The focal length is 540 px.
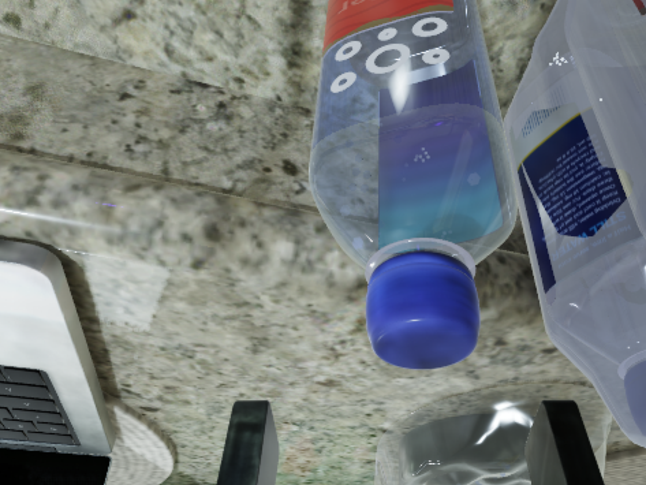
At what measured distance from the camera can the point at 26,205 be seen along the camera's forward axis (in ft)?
0.70

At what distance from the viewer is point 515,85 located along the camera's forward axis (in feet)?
0.92

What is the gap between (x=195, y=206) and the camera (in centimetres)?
22.8

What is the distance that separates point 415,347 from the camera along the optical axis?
0.451 feet

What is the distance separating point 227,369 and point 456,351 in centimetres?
18.9

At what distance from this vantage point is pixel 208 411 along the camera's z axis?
1.151 feet

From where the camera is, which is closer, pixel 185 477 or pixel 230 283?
pixel 230 283

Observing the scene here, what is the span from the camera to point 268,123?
0.943 ft

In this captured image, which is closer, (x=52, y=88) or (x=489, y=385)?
(x=52, y=88)

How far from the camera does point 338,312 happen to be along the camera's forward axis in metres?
0.25

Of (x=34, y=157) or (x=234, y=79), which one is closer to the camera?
(x=34, y=157)

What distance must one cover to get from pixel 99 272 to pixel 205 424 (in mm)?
174

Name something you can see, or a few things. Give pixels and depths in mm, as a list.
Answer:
- water bottle (445, 140): 143 mm

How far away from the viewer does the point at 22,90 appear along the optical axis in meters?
0.26

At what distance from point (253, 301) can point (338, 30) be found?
0.12 m

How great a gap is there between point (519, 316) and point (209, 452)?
27.8 cm

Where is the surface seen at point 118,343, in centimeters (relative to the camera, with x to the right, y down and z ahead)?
(-10.4, 5.2, 28.3)

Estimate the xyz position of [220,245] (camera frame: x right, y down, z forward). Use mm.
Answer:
(-41, 1, 224)
